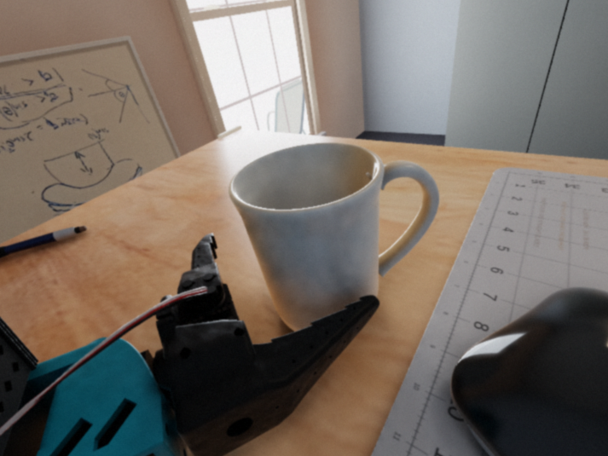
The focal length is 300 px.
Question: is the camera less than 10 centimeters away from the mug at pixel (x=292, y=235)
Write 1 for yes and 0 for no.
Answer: 0

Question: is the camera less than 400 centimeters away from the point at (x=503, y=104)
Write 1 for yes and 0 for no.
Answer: 1

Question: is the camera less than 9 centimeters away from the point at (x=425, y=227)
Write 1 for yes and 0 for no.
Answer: 0

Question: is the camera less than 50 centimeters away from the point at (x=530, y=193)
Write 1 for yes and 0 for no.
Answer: 1

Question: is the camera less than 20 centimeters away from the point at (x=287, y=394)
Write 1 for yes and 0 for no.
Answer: 1

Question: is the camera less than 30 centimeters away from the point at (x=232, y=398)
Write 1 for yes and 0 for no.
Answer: 1

